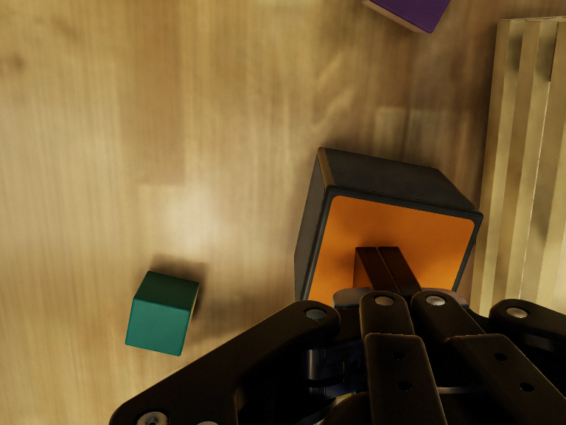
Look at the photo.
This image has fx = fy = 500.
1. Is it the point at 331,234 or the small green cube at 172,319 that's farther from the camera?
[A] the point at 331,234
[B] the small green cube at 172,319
[B] the small green cube at 172,319
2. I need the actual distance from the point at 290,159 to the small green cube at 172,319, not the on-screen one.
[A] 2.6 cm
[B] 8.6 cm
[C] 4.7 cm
[B] 8.6 cm
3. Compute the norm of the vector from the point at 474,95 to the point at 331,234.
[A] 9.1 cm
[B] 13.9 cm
[A] 9.1 cm
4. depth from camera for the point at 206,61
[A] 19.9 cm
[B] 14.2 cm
[A] 19.9 cm
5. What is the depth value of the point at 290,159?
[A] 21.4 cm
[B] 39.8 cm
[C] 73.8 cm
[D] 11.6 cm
[A] 21.4 cm
